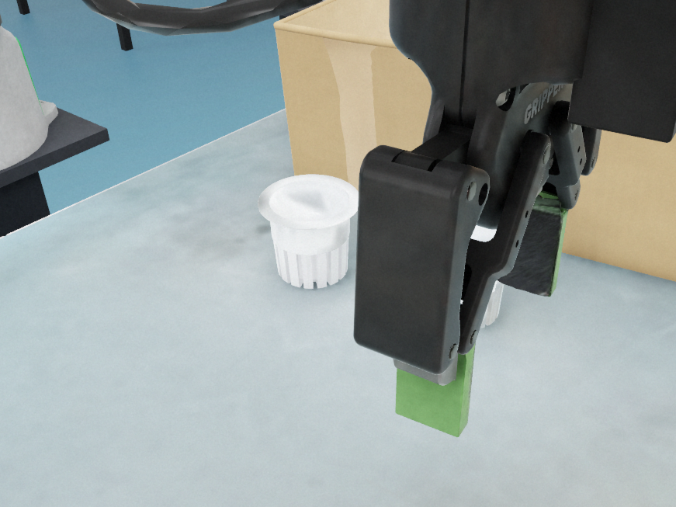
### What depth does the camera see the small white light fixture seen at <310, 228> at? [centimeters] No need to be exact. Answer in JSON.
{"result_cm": 47}

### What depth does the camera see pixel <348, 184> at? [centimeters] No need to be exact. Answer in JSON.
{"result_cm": 51}

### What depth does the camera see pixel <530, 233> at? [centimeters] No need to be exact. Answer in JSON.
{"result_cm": 30}

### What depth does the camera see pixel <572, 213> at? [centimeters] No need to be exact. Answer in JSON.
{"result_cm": 51}

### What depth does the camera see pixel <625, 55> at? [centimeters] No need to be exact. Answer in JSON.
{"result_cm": 18}

